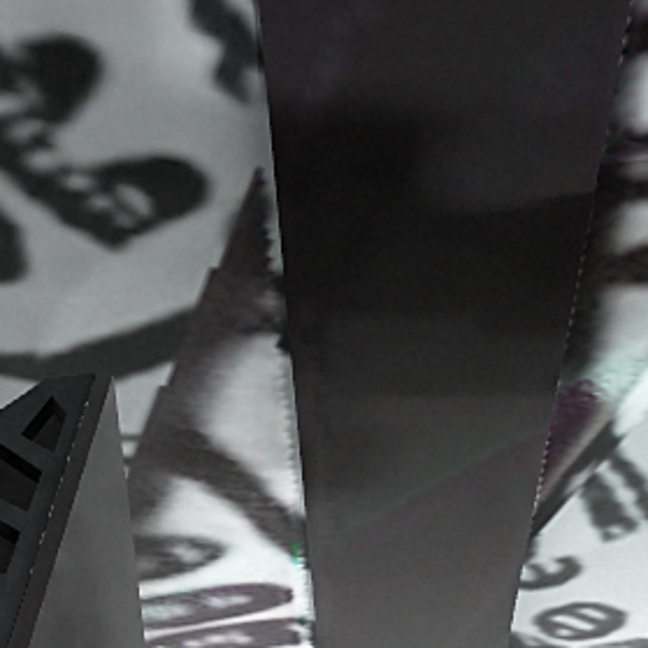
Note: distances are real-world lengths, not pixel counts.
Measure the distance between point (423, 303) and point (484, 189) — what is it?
0.67 inches

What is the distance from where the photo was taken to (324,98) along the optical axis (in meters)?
0.105

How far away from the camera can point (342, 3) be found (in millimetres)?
97

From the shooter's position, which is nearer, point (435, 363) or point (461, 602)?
point (435, 363)

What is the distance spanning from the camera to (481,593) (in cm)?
17.9

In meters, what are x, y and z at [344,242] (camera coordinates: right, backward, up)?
(0.002, -0.120, 0.007)

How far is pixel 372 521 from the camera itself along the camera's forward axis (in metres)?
0.163

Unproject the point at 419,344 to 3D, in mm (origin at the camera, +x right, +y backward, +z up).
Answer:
(9, -133, -2)

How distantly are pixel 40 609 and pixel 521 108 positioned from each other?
0.181 ft

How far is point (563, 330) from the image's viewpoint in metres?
0.130

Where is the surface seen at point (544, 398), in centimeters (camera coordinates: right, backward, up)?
(2.3, -14.0, -0.8)

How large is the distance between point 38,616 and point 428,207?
0.184 feet

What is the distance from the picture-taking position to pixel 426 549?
0.169 metres

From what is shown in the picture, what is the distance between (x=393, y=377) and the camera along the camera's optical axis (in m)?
0.138

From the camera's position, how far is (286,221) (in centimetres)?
11.8

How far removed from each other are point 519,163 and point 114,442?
0.042 meters

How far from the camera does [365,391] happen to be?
140 millimetres

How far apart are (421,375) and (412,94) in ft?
0.132

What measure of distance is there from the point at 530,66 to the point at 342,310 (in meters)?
0.035
